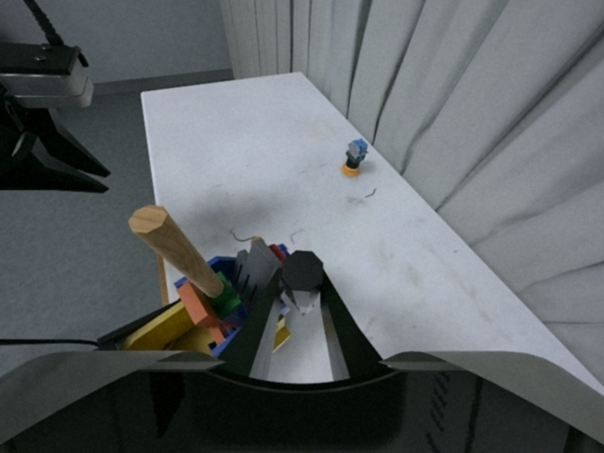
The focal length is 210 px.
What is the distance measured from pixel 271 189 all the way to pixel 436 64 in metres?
0.38

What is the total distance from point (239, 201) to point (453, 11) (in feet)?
1.55

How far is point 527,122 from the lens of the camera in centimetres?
29.5

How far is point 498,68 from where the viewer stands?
294 mm

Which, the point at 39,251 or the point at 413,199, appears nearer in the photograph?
the point at 413,199

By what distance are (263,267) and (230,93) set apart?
685 mm

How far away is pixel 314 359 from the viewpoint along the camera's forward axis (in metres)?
0.29

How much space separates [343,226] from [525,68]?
328mm

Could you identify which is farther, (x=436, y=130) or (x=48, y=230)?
(x=48, y=230)

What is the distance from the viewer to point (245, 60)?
1.39 m

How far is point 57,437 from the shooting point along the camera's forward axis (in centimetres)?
1.5

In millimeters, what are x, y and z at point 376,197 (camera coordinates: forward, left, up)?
(457, -165, 66)

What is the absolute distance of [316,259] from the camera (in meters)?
0.09

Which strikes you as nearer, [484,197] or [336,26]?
[484,197]

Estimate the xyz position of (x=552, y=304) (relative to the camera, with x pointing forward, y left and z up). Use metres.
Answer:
(0.326, -0.397, -0.124)

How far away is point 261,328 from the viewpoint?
3.25 inches

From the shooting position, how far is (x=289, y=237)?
0.39m

